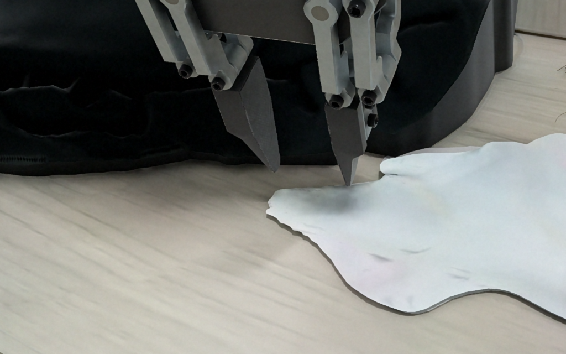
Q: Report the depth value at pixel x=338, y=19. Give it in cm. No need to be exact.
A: ~23 cm.
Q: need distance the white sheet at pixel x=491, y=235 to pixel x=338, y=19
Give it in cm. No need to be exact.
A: ~13 cm.
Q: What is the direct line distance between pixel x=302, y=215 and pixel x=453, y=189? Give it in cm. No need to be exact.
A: ~8 cm.
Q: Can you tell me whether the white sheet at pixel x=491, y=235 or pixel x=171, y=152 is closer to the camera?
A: The white sheet at pixel x=491, y=235.
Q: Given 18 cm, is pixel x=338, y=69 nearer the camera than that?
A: No.
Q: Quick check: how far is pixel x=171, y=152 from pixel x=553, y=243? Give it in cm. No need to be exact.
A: ~19 cm.
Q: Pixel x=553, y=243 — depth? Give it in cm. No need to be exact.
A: ~31 cm.
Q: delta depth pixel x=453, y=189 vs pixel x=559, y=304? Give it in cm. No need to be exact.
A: ~8 cm.
